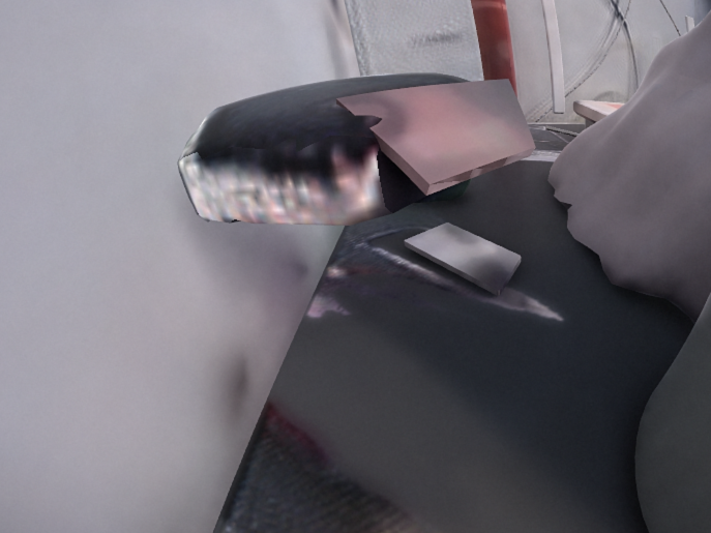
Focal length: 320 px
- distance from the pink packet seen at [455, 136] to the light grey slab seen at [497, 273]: 7.8 centimeters.
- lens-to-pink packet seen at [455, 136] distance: 5.6 centimeters.
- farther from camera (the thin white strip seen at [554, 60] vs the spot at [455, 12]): The thin white strip seen at [554, 60].
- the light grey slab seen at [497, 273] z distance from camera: 11.8 centimeters.
